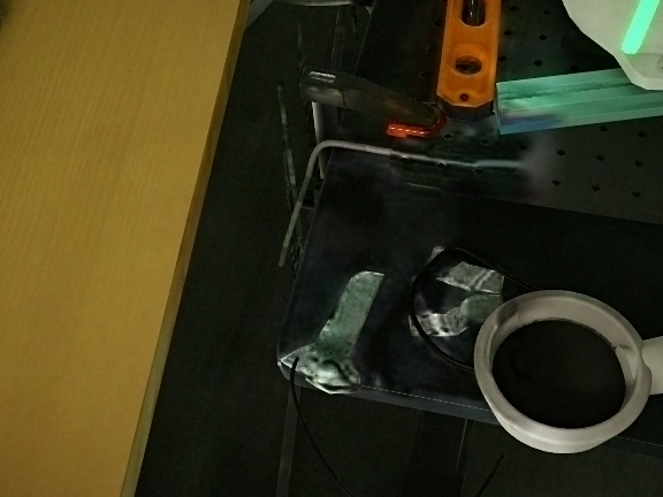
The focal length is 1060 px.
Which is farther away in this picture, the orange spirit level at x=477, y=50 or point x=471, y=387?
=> The orange spirit level at x=477, y=50 is further away.
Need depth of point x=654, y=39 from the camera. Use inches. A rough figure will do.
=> Its depth is about 27 inches.
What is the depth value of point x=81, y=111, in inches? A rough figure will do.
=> That's 29 inches.
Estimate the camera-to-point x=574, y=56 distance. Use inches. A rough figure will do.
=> About 30 inches from the camera.
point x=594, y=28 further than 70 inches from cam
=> No.
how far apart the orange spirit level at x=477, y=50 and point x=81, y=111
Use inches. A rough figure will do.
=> That's roughly 11 inches.
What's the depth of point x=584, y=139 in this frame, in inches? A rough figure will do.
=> The camera is 28 inches from point x=584, y=139.
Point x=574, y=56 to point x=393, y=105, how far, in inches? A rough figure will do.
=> About 6 inches apart.
